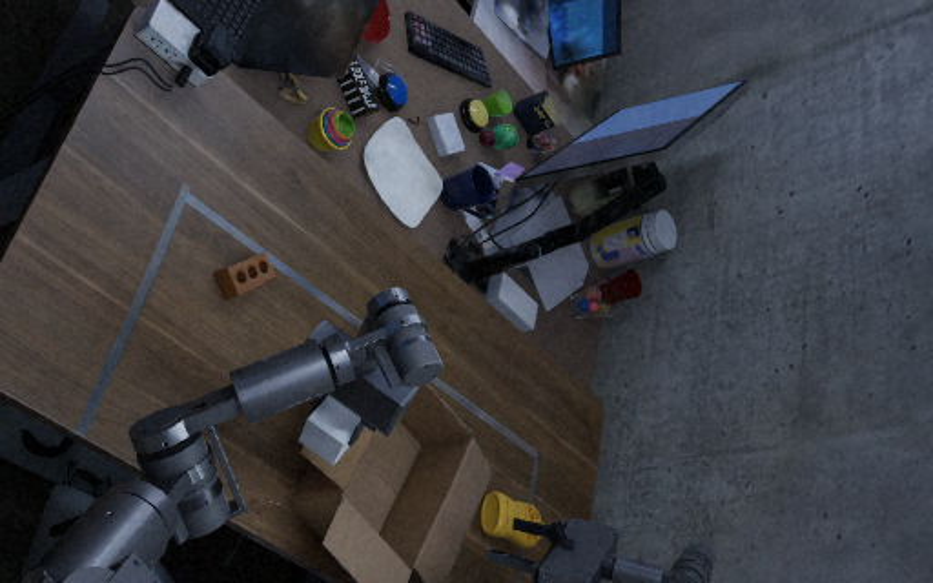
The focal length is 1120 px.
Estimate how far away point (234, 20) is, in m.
2.127
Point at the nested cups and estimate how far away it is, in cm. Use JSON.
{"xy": [321, 132], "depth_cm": 219.2}
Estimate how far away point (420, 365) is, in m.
1.365
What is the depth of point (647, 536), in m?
2.485
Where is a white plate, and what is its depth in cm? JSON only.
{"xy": [392, 150], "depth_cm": 242.1}
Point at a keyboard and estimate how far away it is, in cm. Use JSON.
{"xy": [425, 46], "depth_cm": 258.9}
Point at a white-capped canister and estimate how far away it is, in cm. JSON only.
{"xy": [631, 235], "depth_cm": 291.2}
